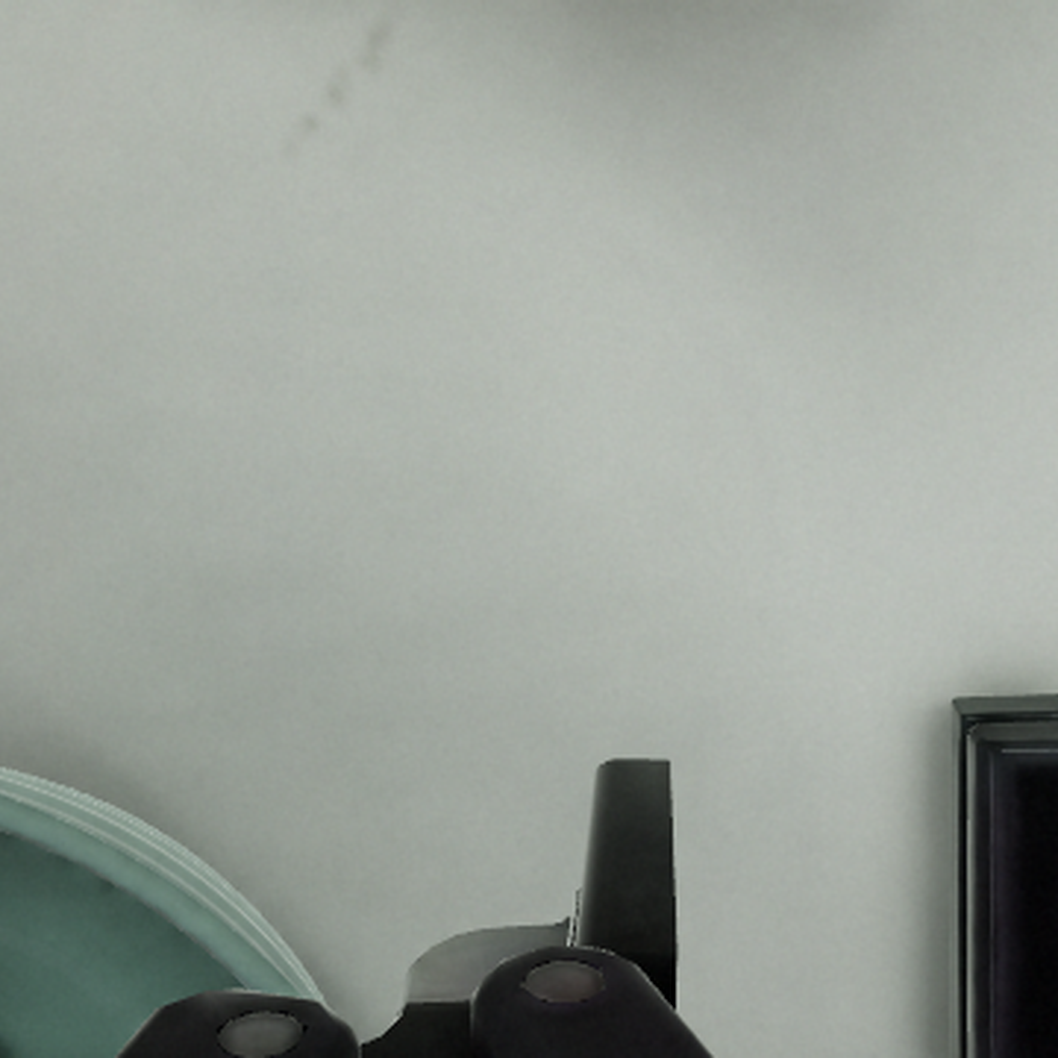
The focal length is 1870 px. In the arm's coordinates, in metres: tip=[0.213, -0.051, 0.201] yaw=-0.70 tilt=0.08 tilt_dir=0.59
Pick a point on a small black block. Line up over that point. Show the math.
Small black block: at (1024, 853)
Where the gripper would land: (825, 530)
Error right in the picture ≈ 0.030 m
Error up in the picture ≈ -0.047 m
Picture right, in the arm's axes = (cos(yaw), sin(yaw)) = (cos(-0.70), sin(-0.70)) = (0.765, -0.644)
Picture up, in the arm's axes = (-sin(yaw), cos(yaw)) = (0.644, 0.765)
Move = error right × picture right + error up × picture up = 0.030 × (0.765, -0.644) + (-0.047) × (0.644, 0.765) = (-0.007, -0.055) m
New position = tip + move = (0.213, -0.051) + (-0.007, -0.055) = (0.206, -0.106) m
Distance to move = √((-0.007)² + (-0.055)²) = 0.055 m
Lined up before the move (within 0.02 m)? 0.055 ≥ 0.02, so no
